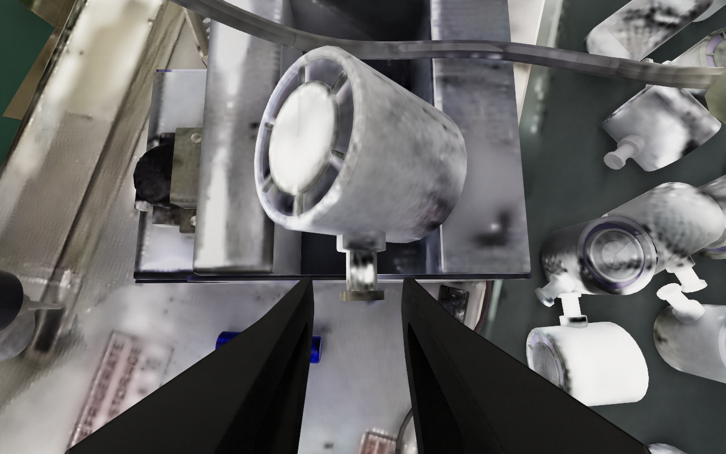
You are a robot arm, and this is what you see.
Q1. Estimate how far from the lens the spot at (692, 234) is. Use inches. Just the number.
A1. 9.3

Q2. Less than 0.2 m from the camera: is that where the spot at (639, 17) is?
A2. No.

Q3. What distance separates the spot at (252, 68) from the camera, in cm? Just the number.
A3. 13.7

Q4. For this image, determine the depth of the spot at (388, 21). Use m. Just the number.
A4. 0.169

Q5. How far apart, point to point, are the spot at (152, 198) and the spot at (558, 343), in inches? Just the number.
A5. 10.2

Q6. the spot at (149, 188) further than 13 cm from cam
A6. Yes.

